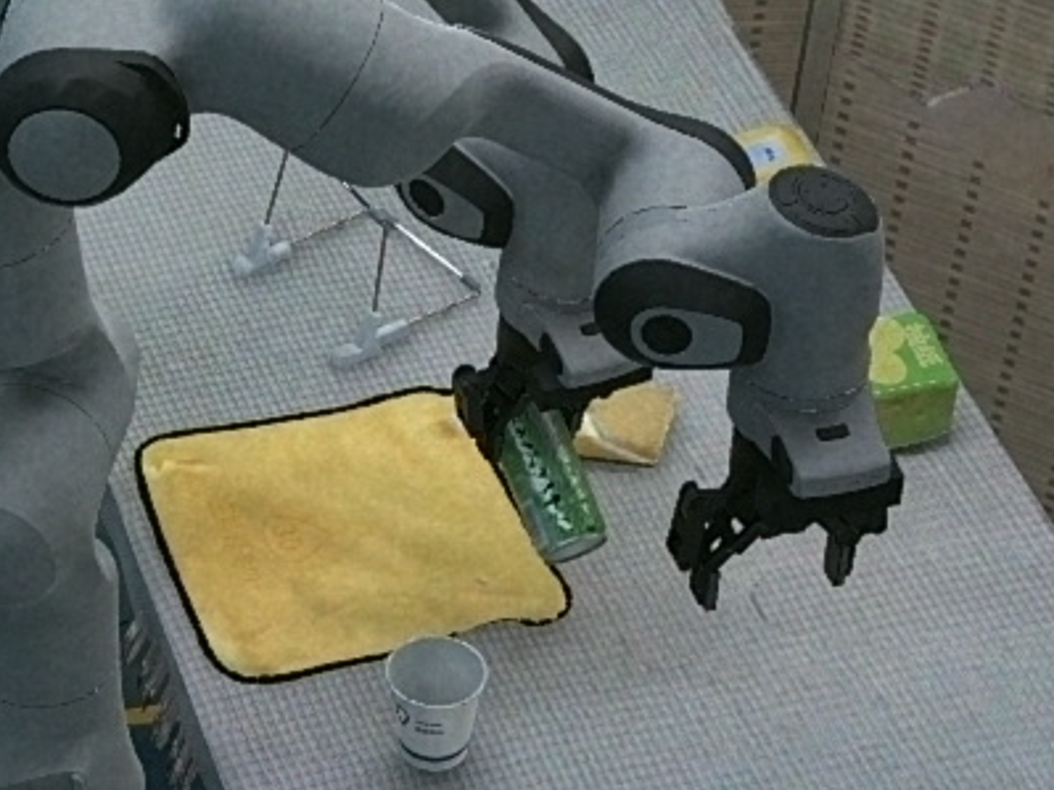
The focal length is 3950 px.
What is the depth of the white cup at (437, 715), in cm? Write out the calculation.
Actual size ≈ 9.9 cm
Edges: (437, 636), (437, 771)
Apparent size = 771 - 636 = 135 px
Depth = focal length * actual size / apparent size = 3950 * 9.9 / 135 = 289.7 cm
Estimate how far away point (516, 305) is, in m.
2.837
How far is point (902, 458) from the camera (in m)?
3.161
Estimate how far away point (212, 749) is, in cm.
292.5
